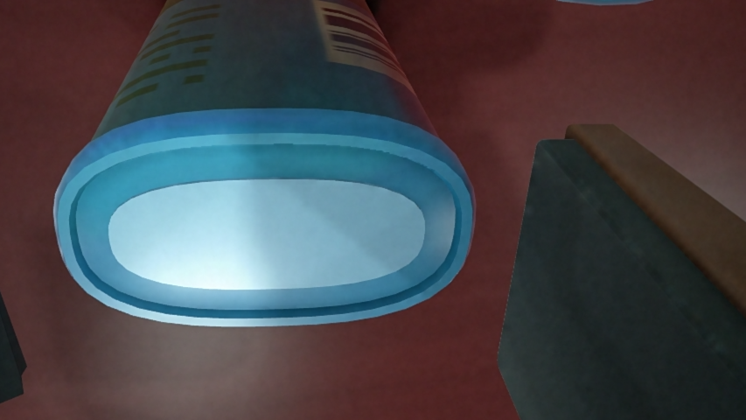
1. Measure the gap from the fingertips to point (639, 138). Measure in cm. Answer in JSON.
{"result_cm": 11.3}
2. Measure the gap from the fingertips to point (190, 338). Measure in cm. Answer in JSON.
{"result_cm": 10.7}
